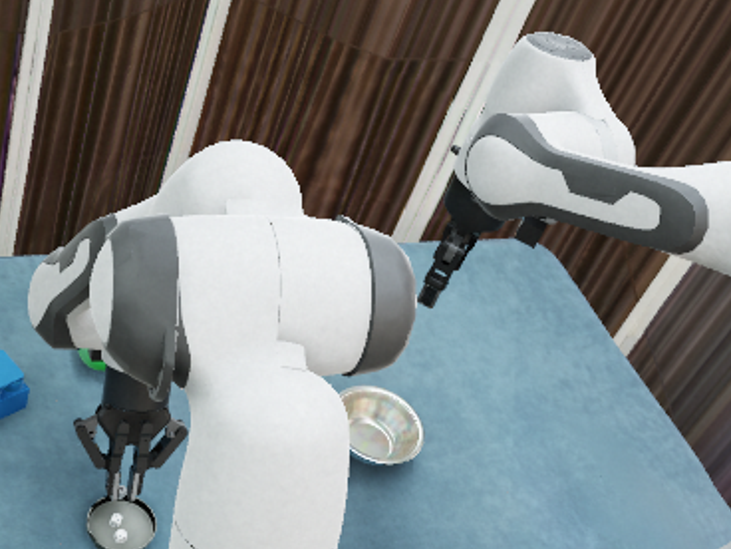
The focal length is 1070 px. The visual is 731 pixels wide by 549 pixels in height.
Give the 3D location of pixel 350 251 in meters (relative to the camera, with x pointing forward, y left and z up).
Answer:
(0.706, 0.010, 0.015)

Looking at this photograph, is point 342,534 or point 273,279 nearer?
point 273,279

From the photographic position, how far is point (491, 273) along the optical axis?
74.24 inches

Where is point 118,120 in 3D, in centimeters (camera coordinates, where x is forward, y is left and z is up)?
(196.5, 45.1, 28.0)

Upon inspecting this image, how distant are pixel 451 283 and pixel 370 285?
1.135 m

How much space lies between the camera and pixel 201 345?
0.659 meters

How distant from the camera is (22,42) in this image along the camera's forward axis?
158.6 centimetres

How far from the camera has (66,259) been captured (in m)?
0.961

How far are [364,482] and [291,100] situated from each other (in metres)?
0.897

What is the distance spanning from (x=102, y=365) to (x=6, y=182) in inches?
19.10

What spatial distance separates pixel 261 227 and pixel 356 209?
1.468 metres

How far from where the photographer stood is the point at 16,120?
5.463 ft

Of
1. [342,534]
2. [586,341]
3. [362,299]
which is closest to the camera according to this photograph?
[362,299]

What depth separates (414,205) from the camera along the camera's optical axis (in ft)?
6.740

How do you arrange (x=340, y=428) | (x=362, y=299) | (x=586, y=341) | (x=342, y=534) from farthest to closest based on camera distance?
(x=586, y=341)
(x=342, y=534)
(x=362, y=299)
(x=340, y=428)

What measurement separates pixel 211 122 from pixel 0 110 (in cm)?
60.6

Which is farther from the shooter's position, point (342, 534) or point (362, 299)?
point (342, 534)

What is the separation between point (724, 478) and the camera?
210.1 centimetres

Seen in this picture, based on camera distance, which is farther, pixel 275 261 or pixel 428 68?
pixel 428 68

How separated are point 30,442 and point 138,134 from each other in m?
0.899

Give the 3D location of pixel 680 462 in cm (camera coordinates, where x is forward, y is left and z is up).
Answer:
(168.6, -50.0, -29.8)

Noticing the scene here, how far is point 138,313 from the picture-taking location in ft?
2.134

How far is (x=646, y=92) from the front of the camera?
73.18 inches
